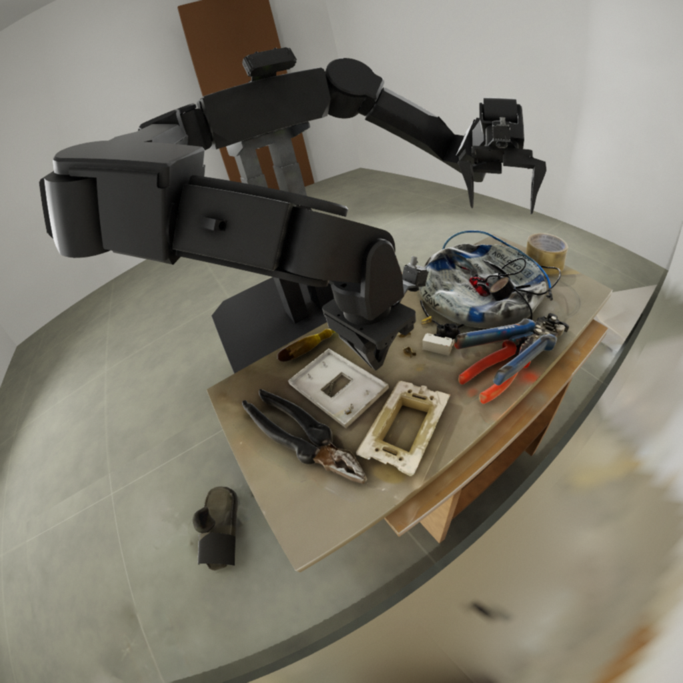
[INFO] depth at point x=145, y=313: 182.3 centimetres
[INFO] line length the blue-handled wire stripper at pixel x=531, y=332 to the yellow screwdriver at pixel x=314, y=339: 34.0 centimetres
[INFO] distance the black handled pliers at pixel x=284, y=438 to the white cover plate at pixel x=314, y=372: 12.9 centimetres
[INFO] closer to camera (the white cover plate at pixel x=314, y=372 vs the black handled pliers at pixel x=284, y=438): the black handled pliers
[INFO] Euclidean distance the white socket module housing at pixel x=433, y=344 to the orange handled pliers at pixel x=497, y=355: 9.7 centimetres
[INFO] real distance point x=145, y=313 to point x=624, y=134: 294.5 centimetres
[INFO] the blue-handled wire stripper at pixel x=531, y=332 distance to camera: 44.4 centimetres
